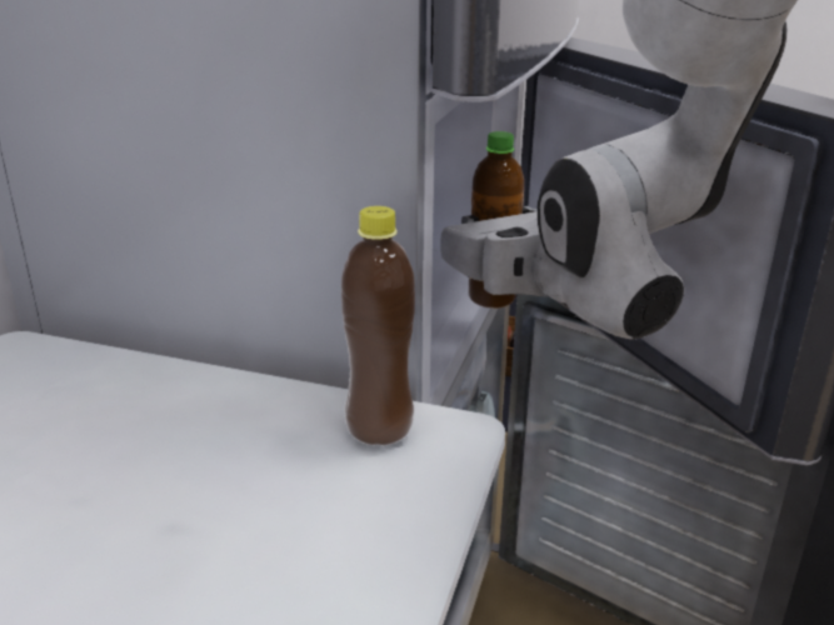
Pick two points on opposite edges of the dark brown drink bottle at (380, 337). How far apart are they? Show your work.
Real size ≈ 5.7 cm
Edges: (345, 337), (411, 337)
Size in the image = 411 − 345 = 66 px
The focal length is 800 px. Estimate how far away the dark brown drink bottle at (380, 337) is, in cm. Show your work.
Distance = focal length × real size ÷ size in the image = 800 × 5.7 ÷ 66 = 69.1 cm
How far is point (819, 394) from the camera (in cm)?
81.3
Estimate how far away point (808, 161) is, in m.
0.740
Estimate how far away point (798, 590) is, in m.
0.923
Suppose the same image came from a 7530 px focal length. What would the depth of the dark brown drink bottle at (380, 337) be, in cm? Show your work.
Distance = focal length × real size ÷ size in the image = 7530 × 5.7 ÷ 66 = 650.3 cm
